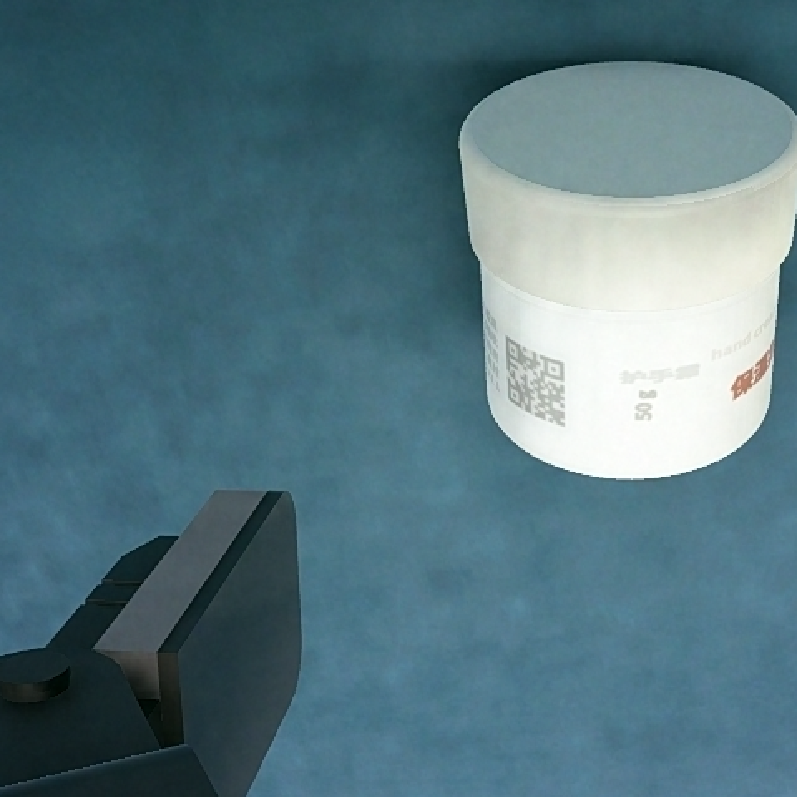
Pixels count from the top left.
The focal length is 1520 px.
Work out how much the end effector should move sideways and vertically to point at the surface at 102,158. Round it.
0.10 m to the left and 0.02 m up should do it.
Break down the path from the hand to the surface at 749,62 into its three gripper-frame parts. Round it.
0.02 m to the right, 0.04 m up and 0.13 m forward, gripper frame.
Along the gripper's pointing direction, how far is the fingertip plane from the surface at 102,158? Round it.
0.13 m ahead.
